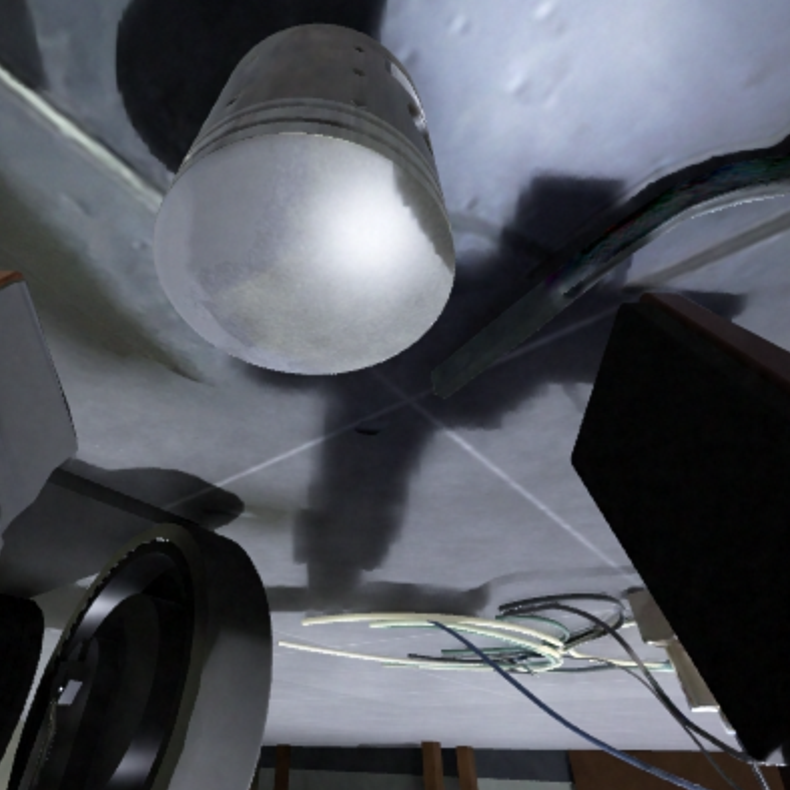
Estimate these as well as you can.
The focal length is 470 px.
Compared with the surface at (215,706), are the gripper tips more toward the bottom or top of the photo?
top

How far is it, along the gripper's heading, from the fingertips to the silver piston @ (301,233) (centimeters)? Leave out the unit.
2.1

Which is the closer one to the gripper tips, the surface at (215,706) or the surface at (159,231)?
surface at (159,231)

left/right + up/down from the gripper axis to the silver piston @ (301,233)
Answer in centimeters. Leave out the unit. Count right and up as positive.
(-0.5, 1.4)

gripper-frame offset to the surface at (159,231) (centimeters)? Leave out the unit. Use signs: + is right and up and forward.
(-3.0, 1.3, 2.6)

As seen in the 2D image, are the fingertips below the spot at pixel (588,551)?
no

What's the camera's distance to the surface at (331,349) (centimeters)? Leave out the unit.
9.7

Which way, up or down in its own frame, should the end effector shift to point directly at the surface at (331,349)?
down

